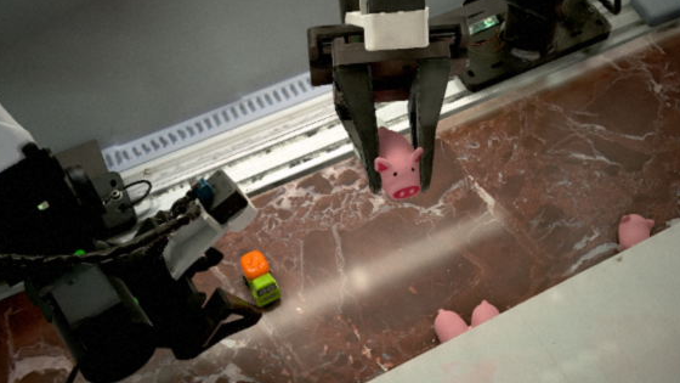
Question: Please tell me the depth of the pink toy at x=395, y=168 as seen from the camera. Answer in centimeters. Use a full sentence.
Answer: The pink toy at x=395, y=168 is at a depth of 53.6 cm.

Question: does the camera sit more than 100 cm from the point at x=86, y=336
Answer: no

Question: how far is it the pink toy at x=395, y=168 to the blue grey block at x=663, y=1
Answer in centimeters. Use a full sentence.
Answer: Going straight from the pink toy at x=395, y=168 to the blue grey block at x=663, y=1 covers 67.7 cm.

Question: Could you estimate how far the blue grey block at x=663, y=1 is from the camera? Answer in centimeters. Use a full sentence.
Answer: The camera depth at the blue grey block at x=663, y=1 is 106.4 cm.

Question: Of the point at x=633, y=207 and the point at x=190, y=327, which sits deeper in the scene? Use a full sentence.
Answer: Seen from the camera, of the point at x=633, y=207 and the point at x=190, y=327 the further one is the point at x=633, y=207.

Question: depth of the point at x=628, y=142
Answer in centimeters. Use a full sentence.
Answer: The point at x=628, y=142 has a depth from the camera of 98.0 cm.

